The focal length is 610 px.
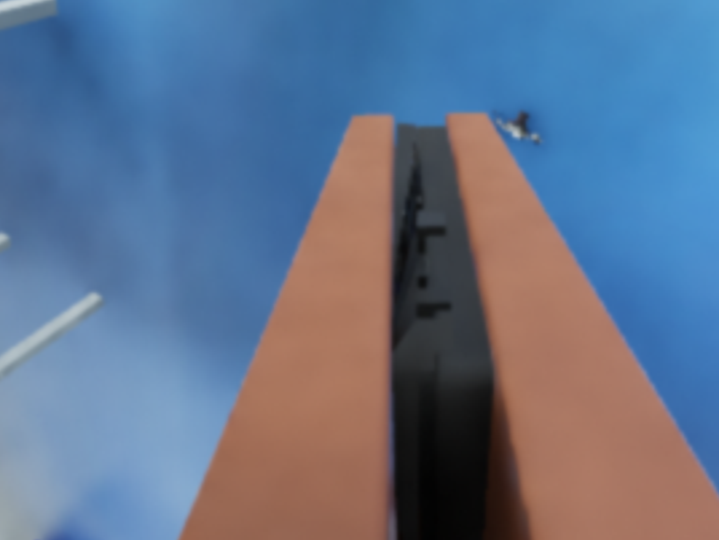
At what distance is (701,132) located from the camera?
0.62 m

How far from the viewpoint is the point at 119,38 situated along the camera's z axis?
3.382 feet

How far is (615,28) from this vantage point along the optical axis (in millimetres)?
608

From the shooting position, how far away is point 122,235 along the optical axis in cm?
138.2

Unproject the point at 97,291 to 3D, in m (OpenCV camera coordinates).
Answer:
(-0.642, 0.040, 1.595)

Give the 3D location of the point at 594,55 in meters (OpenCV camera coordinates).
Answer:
(0.259, -0.238, 0.636)

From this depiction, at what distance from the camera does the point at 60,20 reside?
1085mm

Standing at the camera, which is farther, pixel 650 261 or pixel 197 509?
pixel 650 261

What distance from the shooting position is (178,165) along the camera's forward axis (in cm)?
113.9

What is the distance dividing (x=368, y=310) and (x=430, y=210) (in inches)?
0.53

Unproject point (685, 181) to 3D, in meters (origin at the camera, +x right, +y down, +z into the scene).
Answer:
(0.370, -0.103, 0.662)

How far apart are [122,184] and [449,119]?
4.316ft

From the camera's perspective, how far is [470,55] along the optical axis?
71.3 cm

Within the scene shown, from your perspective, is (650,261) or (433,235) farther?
(650,261)

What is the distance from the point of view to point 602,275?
2.599ft

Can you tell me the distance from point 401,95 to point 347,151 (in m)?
0.78

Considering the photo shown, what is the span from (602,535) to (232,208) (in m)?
1.14

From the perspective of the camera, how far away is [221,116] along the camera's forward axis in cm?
100.6

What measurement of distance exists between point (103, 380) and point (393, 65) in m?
1.47
